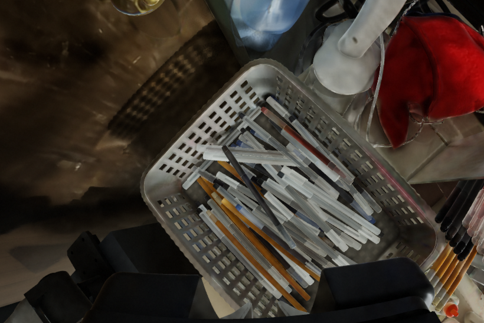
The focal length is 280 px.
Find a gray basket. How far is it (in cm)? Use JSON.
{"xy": [162, 183], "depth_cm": 32.7}
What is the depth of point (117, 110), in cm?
34.2
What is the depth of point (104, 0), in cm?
20.2
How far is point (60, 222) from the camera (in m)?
0.426
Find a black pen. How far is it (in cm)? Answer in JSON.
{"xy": [287, 237], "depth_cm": 31.3}
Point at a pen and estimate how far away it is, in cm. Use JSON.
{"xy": [333, 167], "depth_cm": 30.4}
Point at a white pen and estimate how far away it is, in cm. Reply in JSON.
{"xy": [325, 228], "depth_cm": 31.2}
